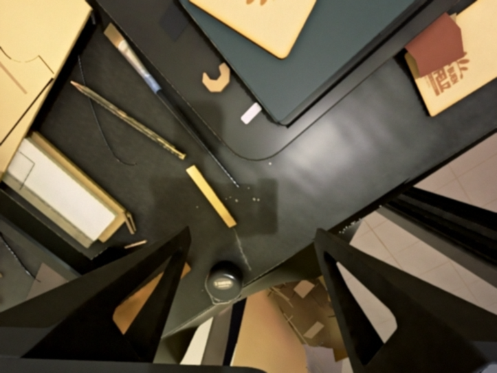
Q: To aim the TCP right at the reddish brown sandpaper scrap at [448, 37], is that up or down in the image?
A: up
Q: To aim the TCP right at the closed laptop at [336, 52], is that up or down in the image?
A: up
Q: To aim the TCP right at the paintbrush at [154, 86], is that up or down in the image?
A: up
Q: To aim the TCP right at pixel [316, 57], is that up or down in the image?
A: up
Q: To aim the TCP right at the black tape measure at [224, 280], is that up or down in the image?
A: down
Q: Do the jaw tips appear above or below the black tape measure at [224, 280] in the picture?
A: above
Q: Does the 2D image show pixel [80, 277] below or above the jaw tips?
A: below
